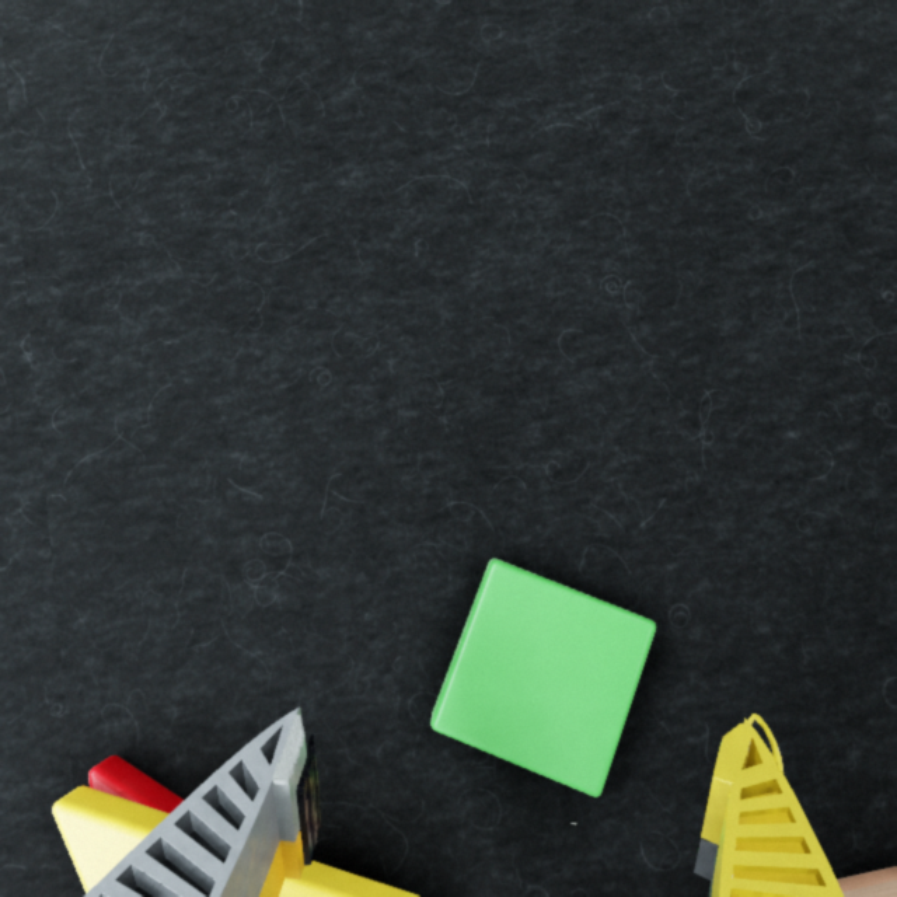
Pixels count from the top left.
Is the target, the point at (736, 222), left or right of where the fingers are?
Hmm, right.
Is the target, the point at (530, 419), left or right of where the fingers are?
Hmm, right.
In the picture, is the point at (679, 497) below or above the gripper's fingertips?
In the picture, the point at (679, 497) is above the gripper's fingertips.
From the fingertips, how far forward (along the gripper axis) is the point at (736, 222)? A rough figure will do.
Around 0.08m forward.
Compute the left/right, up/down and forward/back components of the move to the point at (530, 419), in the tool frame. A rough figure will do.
The gripper should go 0.02m right, 0.04m up and 0.06m forward.
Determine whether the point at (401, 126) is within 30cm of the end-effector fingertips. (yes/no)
yes
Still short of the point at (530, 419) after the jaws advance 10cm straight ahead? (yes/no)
no
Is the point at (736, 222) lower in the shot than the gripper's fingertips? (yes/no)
No.
